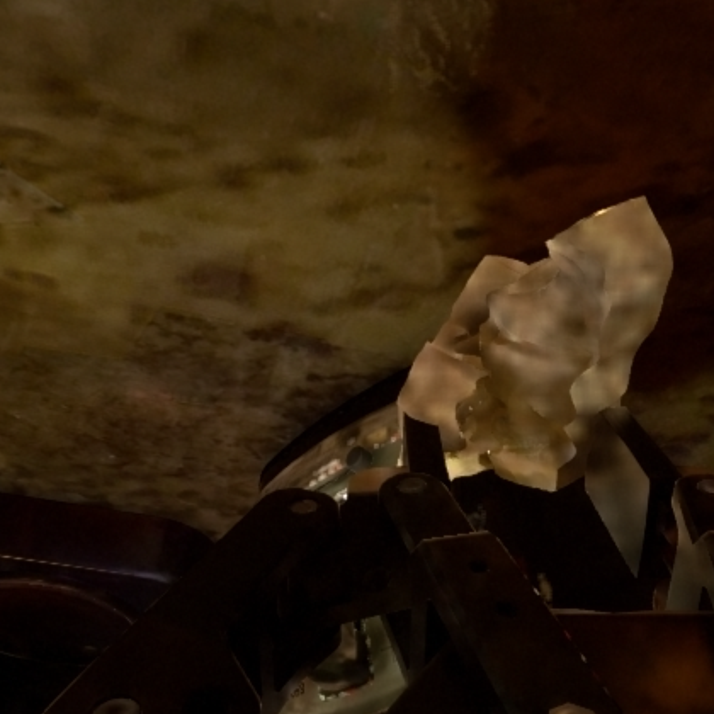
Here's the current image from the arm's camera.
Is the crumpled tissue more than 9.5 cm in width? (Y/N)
N
